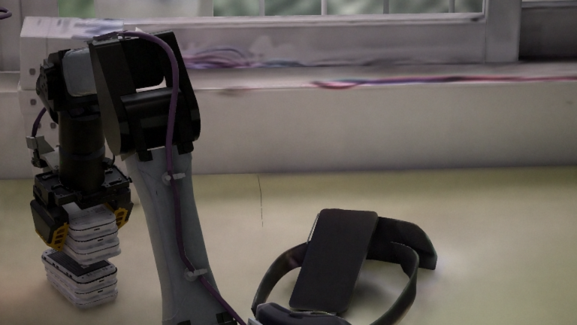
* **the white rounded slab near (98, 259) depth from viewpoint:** 7 feet
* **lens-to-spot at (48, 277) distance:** 8 feet
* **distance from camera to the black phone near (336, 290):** 7 feet
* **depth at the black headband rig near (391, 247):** 8 feet
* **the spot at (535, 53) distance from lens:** 9 feet
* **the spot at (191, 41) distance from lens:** 8 feet
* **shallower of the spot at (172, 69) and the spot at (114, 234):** The spot at (172, 69)
